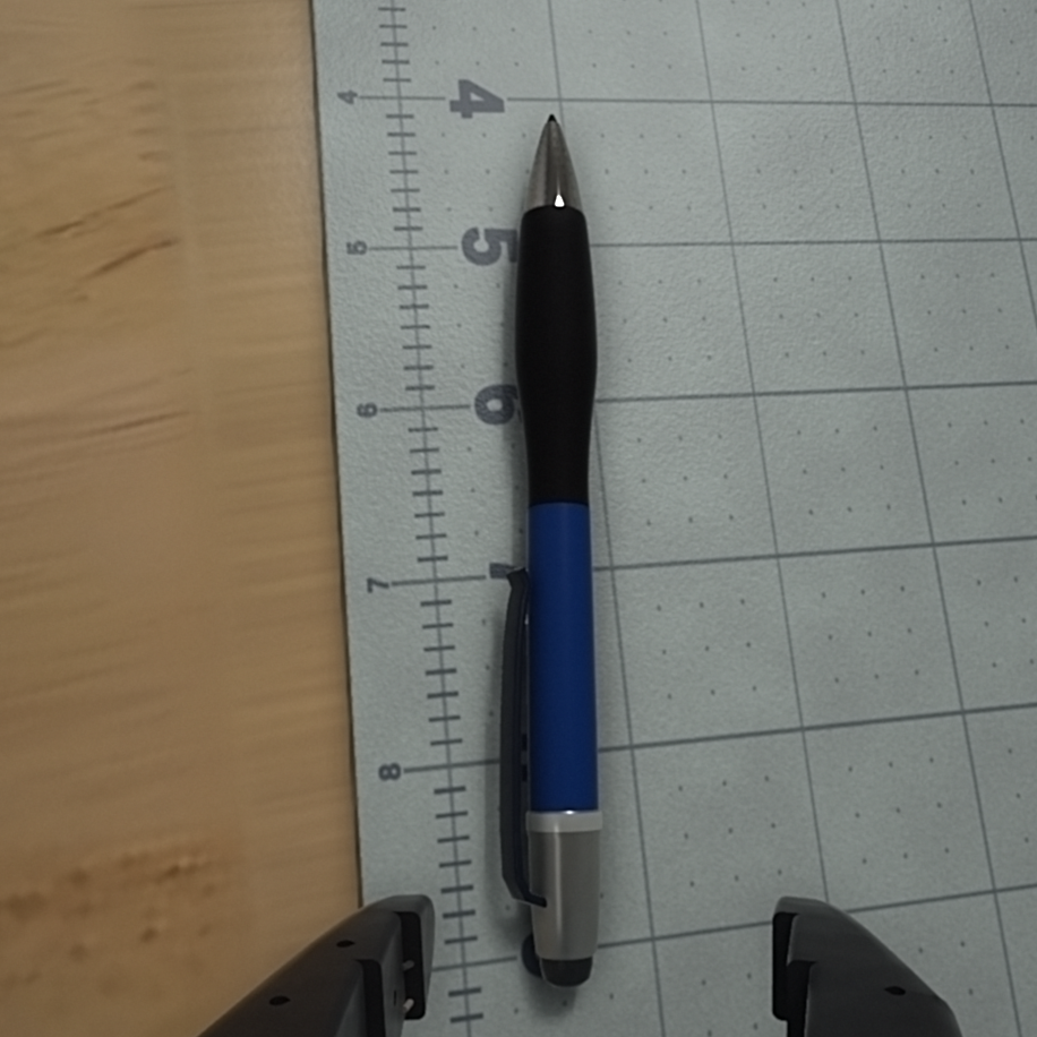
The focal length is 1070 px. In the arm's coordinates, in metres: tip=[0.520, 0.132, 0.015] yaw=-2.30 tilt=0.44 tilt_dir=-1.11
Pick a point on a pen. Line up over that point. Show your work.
Pen: at (554, 481)
Spot straight below the gripper: (531, 890)
Gap right in the picture ≈ 0.002 m
Gap up in the picture ≈ 0.053 m
Picture right, in the arm's axes = (cos(yaw), sin(yaw)) = (cos(-2.30), sin(-2.30)) = (-0.666, -0.746)
Picture up, in the arm's axes = (-sin(yaw), cos(yaw)) = (0.746, -0.666)
Move = gap right × picture right + gap up × picture up = 0.002 × (-0.666, -0.746) + 0.053 × (0.746, -0.666) = (0.038, -0.037) m
Target = tip + move = (0.520, 0.132) + (0.038, -0.037) = (0.558, 0.095) m
Length of the move = √(0.038² + (-0.037)²) = 0.053 m
Lined up already (within 0.02 m)? 0.053 ≥ 0.02, so no
